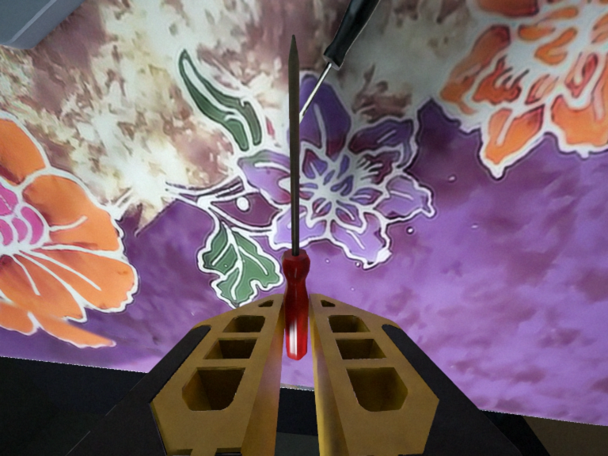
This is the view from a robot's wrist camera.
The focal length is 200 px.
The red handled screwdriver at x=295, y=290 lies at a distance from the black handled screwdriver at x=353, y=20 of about 4.1 inches.
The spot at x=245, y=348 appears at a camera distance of 2.3 inches.
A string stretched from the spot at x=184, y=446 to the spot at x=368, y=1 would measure 5.1 inches.
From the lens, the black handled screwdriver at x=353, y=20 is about 3.0 inches away.
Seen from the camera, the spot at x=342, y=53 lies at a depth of 3.2 inches.
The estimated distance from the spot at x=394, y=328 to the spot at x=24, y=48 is 7.5 inches.
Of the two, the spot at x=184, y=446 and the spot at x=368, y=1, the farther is the spot at x=368, y=1.
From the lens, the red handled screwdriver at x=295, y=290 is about 3.0 inches away.
